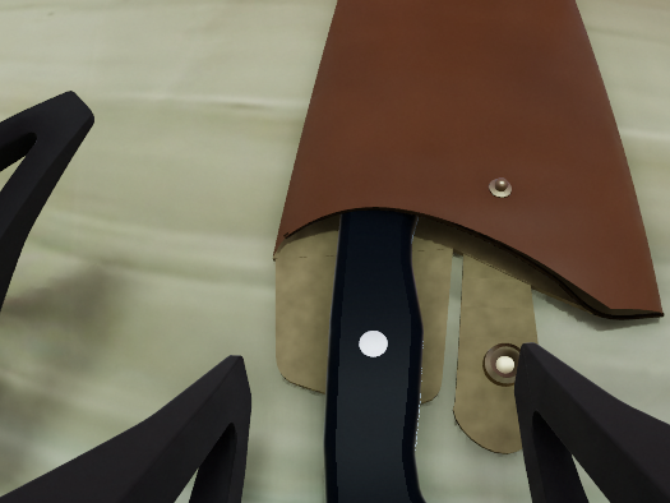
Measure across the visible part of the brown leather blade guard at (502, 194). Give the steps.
True span ~ 12.1 cm
Endpoints: (298, 143), (645, 230)
Apparent span = sqrt((645 - 298)**2 + (230 - 143)**2) = 358 px
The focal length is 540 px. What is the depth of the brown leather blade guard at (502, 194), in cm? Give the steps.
Distance from the camera = focal length * true span / apparent span = 540 * 12.1 / 358 = 18.3 cm
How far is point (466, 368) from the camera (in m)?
0.143
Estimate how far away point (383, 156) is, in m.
0.176
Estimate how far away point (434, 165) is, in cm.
17.3
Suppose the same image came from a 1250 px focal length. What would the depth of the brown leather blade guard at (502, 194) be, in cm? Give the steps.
Distance from the camera = focal length * true span / apparent span = 1250 * 12.1 / 358 = 42.2 cm
